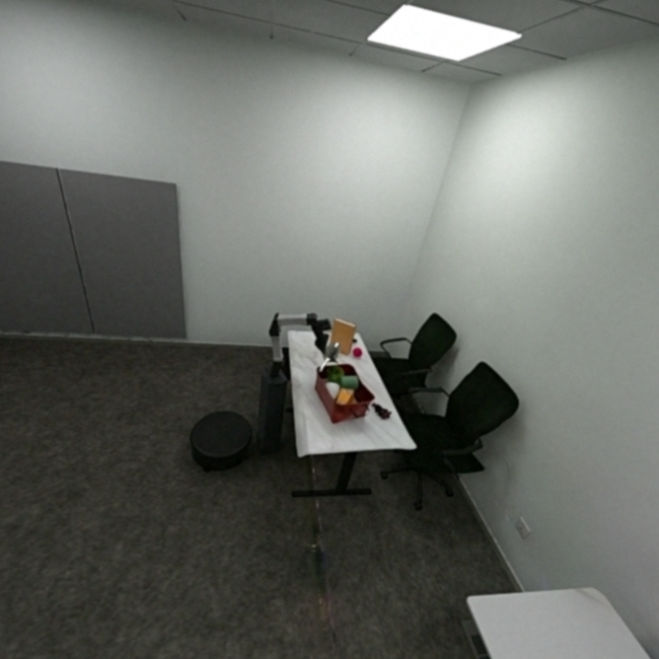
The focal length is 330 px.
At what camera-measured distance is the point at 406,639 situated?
5.652ft

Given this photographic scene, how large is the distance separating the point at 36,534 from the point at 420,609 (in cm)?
222.1

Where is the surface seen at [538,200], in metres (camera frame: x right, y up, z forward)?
(1.260, 0.787, 2.047)

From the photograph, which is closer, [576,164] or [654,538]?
[654,538]

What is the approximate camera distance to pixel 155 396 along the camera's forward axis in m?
2.851

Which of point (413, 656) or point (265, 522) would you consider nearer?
point (413, 656)

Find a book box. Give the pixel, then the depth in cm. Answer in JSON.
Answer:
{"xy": [344, 328], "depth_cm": 252.3}

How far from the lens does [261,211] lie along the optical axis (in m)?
2.987

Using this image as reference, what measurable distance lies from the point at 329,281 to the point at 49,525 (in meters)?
2.838

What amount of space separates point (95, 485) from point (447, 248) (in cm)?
325.4

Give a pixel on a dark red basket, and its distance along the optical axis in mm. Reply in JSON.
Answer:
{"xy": [361, 396], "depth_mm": 2068}

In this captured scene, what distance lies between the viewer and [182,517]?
2024 mm

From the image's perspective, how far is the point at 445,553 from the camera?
7.015 ft

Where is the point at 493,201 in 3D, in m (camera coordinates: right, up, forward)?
(1.180, 0.930, 2.425)

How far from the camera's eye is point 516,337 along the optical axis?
84.67 inches

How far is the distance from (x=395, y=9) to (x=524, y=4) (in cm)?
57.2

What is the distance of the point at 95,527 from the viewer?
6.184 ft

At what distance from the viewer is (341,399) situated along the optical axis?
6.516ft

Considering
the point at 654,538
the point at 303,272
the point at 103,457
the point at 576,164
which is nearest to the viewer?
the point at 654,538
